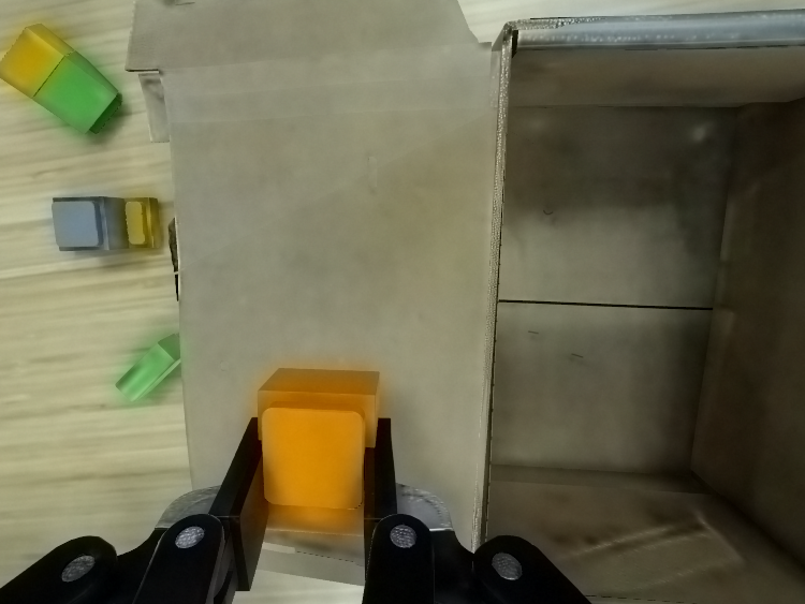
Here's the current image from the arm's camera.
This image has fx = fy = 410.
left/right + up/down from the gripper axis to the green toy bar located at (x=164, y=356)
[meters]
0.116 meters left / 0.034 meters down.
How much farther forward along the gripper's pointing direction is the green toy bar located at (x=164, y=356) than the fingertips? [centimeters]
12.9 centimeters.
